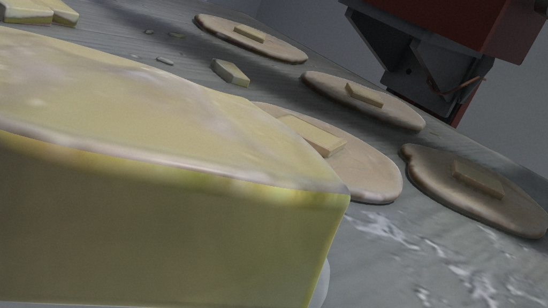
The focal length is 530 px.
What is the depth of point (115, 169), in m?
0.101
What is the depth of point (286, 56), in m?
0.461
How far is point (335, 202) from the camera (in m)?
0.130
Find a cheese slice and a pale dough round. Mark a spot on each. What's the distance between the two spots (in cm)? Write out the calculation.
Cheese slice: at (244, 31), depth ≈ 47.3 cm
Pale dough round: at (325, 82), depth ≈ 42.5 cm
Offset across the image ≈ 8.6 cm
Depth offset = 47.3 − 42.5 = 4.8 cm
Total distance = √(offset across the image² + depth offset²) = √(8.6² + 4.8²) = 9.8 cm
